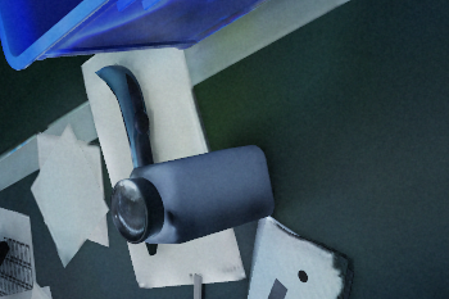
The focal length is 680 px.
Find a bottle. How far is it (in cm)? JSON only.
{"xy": [205, 190], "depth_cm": 51.5}
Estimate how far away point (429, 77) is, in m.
0.440
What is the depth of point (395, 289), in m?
0.475
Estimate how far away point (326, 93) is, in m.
0.507
